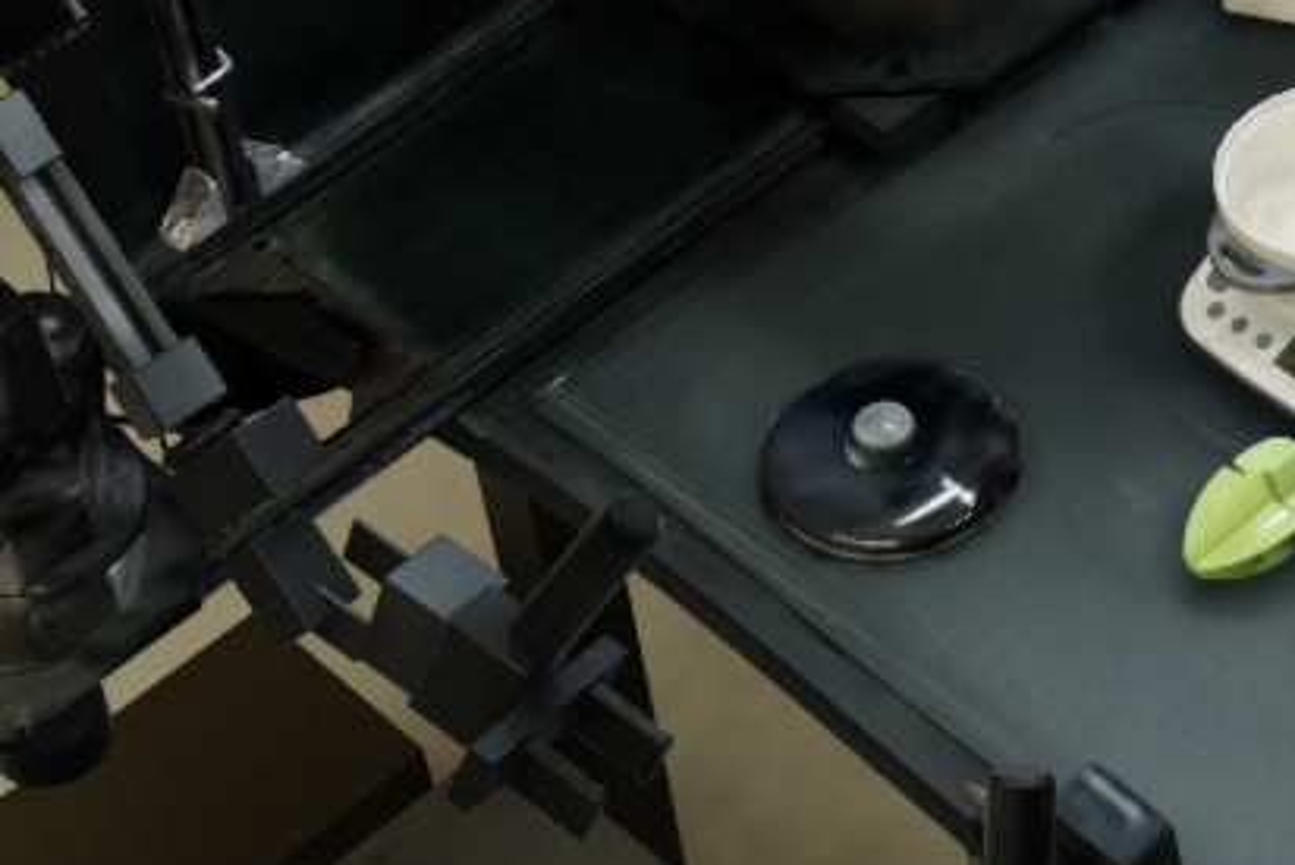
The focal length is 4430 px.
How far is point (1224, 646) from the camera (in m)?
1.929
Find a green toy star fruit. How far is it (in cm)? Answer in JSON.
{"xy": [1293, 467], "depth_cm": 194.1}
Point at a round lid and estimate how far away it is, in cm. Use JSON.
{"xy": [935, 435], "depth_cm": 200.9}
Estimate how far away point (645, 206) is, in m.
2.153
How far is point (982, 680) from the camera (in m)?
1.925
